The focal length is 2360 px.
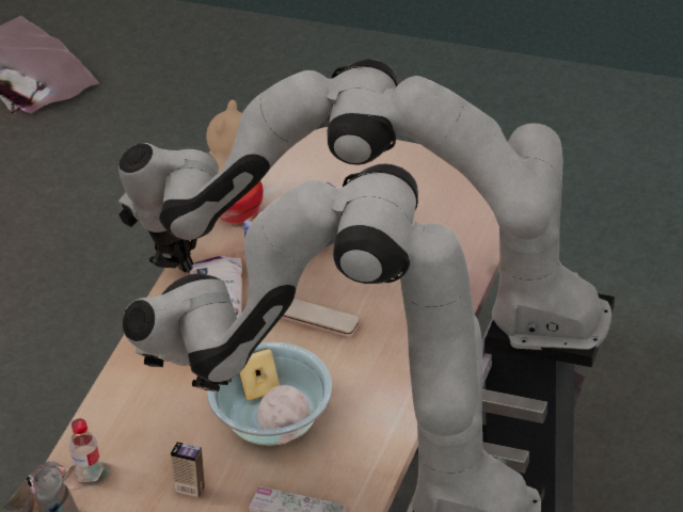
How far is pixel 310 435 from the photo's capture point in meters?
4.291

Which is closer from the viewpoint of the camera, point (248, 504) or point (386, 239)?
point (386, 239)

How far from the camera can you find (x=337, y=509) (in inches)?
162.35

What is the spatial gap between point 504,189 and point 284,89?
1.405ft

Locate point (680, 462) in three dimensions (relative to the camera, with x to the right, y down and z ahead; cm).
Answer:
(74.6, 45.5, 519.2)

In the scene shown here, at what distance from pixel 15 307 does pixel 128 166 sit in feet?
4.655

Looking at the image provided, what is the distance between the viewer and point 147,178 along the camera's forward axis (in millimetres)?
4361

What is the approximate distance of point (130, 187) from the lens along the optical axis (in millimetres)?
4378

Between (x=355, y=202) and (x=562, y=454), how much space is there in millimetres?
1179

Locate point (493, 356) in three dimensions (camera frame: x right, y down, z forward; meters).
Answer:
(0.289, 0.191, 4.473)

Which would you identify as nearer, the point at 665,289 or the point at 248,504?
the point at 248,504

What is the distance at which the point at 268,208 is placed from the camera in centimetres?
374.9

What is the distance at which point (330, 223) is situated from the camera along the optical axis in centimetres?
369.3

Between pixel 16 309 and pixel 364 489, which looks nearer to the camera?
pixel 364 489

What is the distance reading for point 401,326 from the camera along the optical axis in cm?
449.0

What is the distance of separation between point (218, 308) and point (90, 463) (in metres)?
0.480

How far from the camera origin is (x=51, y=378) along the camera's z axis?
550.2 cm
